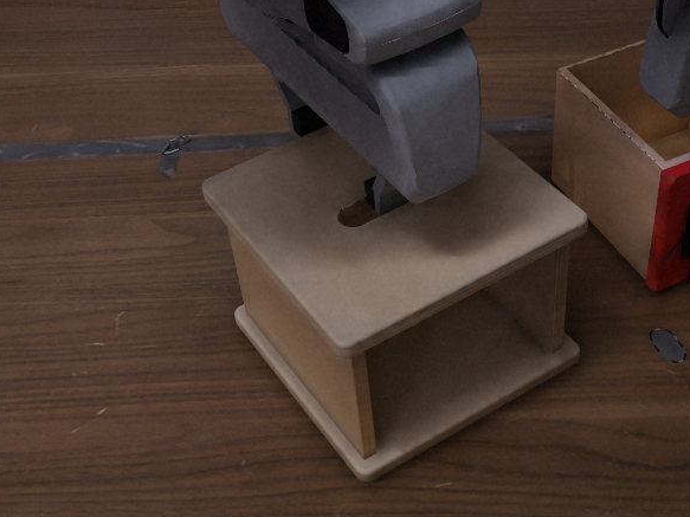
[request] Give me the depth of the small wooden box at (388,374). I need it in mm.
[reply] 649 millimeters.
[request] depth check: the surface at (681,77) vs the surface at (406,173), which is farther
[reply] The surface at (681,77).
[request] Which one is closer to the lens, the surface at (510,221) or the surface at (44,263), in this image?
[reply] The surface at (510,221).
[request] distance from camera to the surface at (253,289) (mm)?
[reply] 653 millimeters.
[request] What's the depth of the surface at (217,461) in this frame (mm)?
[reply] 628 millimeters.
[request] At what distance from the camera does the surface at (548,275) appear (mm)?
[reply] 612 millimeters.
